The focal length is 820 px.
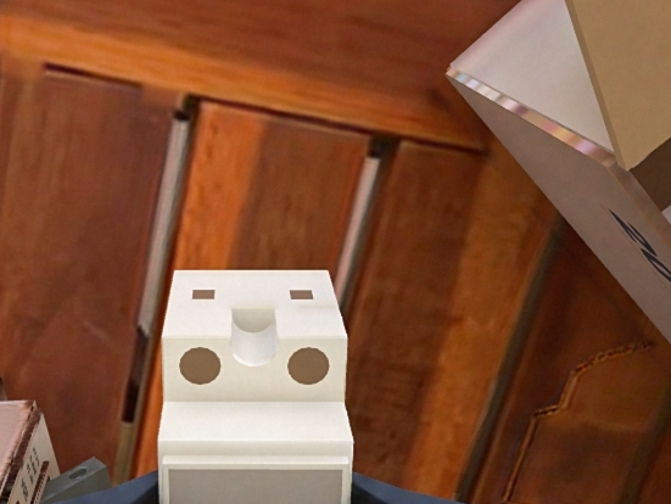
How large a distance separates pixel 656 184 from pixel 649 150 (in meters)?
0.11

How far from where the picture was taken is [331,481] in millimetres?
145

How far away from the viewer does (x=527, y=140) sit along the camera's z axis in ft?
0.56

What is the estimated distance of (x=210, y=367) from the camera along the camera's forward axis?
0.15 meters

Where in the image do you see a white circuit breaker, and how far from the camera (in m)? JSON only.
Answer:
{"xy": [228, 409], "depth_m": 0.152}

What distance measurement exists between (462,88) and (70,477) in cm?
13.6

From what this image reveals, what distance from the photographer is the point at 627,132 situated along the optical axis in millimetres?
117

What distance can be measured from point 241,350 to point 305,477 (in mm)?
26

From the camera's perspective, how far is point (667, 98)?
11.6 centimetres

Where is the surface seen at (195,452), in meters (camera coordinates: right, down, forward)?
(-0.025, 0.035, 0.143)

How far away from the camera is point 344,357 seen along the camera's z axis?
0.15 metres

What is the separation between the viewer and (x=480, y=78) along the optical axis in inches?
7.23

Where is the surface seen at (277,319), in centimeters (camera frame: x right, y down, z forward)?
(-1.1, 1.3, 15.8)

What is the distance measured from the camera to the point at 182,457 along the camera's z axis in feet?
0.47

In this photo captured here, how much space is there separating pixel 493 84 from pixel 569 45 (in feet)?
0.06
